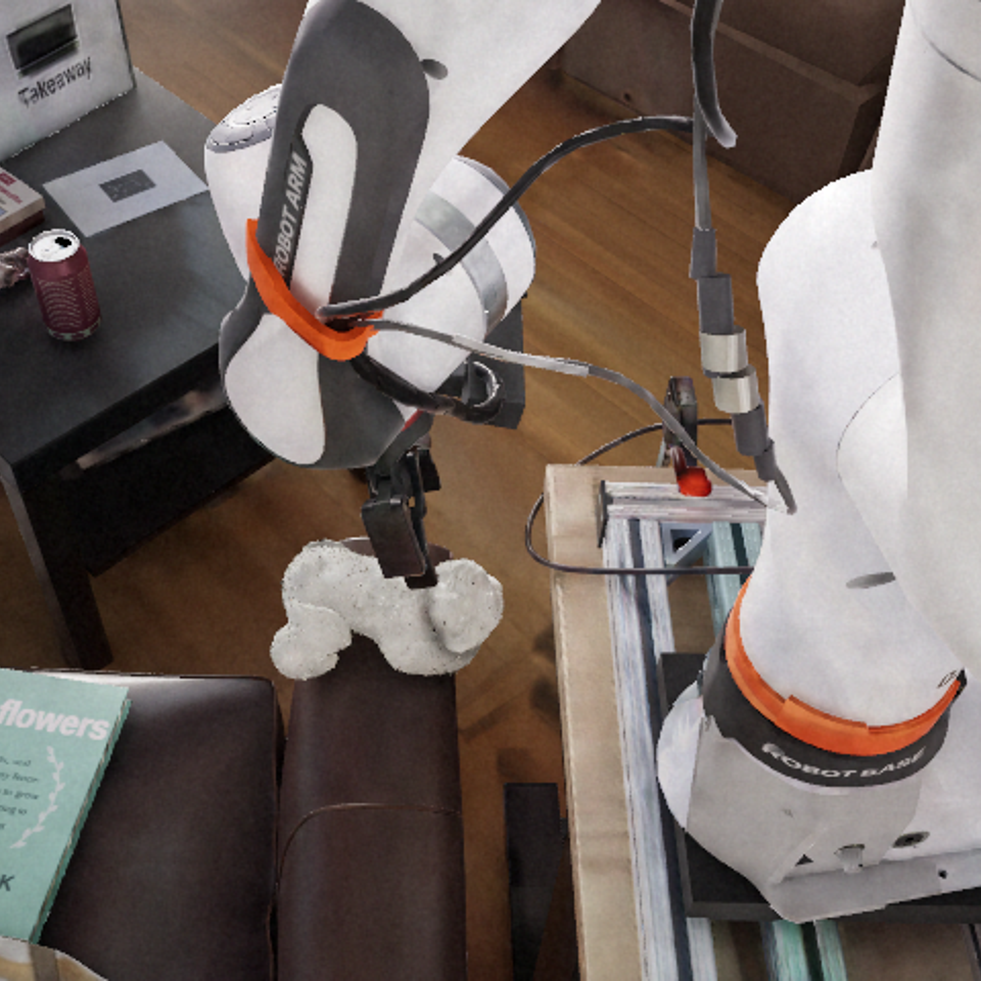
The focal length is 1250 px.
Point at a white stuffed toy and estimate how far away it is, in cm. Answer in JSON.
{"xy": [319, 603], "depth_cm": 93.6}
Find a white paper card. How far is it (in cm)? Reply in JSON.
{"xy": [123, 191], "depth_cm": 165.3}
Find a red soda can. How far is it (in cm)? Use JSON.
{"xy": [52, 285], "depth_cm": 139.6}
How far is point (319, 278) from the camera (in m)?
0.516
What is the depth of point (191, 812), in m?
1.085
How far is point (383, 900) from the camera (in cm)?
85.9
